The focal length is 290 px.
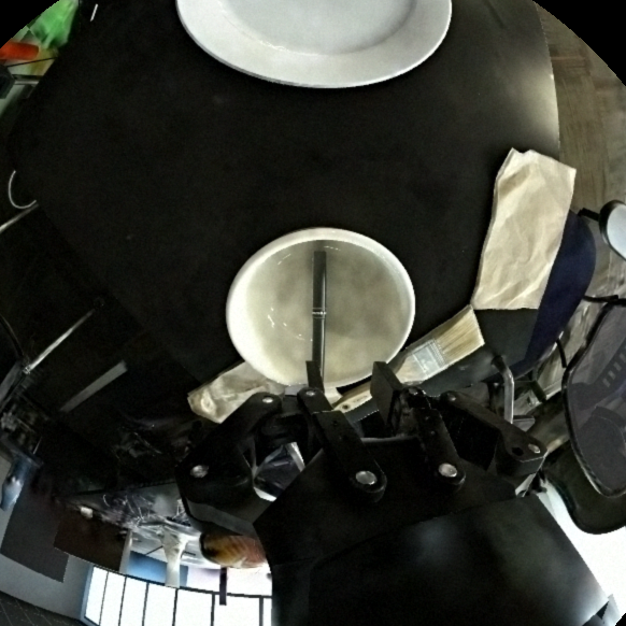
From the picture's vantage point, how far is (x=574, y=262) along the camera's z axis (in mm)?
515

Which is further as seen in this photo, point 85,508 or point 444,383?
point 85,508

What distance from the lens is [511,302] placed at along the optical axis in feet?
0.88

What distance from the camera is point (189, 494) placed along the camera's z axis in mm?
66

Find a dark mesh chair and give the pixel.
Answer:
(623,358)

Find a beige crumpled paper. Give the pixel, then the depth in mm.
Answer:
(514, 280), 251 mm

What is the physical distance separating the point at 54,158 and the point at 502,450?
0.36 m

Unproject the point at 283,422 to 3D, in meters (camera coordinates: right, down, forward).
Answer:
(-0.012, 0.045, 0.113)

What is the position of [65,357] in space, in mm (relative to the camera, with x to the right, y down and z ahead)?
(-1334, 195, 1152)

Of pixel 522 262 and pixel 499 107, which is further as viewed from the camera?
pixel 522 262

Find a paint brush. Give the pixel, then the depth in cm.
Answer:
(467, 330), 27.4 cm

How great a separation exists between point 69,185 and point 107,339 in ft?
4.01

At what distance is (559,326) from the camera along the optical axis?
0.63 meters

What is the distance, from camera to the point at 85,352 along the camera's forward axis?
1.14 meters

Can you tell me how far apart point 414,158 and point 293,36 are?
12.8cm

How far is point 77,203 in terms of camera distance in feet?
0.60

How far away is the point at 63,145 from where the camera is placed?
0.15 metres

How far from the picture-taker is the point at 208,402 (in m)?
0.32

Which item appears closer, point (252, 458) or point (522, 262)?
point (252, 458)

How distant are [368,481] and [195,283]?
0.732ft
